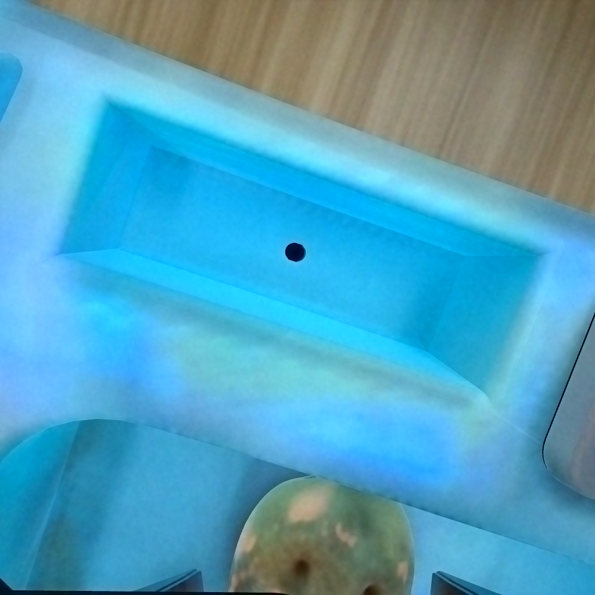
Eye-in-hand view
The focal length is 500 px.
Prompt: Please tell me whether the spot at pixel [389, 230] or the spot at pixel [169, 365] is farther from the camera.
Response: the spot at pixel [389, 230]

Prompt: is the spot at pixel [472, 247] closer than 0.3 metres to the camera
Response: yes

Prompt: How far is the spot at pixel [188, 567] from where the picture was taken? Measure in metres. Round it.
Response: around 0.16 metres

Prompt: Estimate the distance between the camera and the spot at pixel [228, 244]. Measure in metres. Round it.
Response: around 0.13 metres

